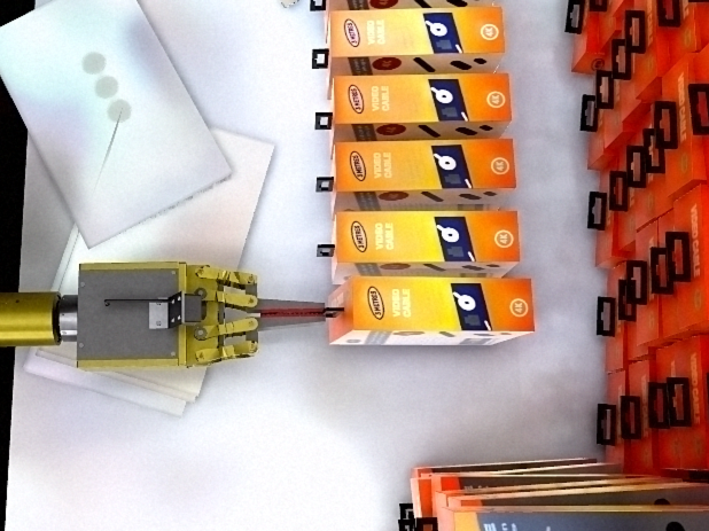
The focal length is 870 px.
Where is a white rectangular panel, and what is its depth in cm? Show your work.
Location: (142, 151)
Endpoints: (34, 143), (176, 71)
Apparent size = √((176 - 34)² + (143 - 71)²) = 159 px
Real size ≈ 16.0 cm
Distance from the camera = focal length · real size / apparent size = 870 · 16.0 / 159 = 87.5 cm
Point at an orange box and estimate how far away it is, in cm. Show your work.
Location: (464, 309)
Endpoints: (324, 309), (533, 312)
Apparent size = √((533 - 324)² + (312 - 309)²) = 209 px
Real size ≈ 17.8 cm
Distance from the camera = focal length · real size / apparent size = 870 · 17.8 / 209 = 74.1 cm
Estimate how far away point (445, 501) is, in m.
0.585
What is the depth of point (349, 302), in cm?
73.7
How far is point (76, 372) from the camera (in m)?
0.838
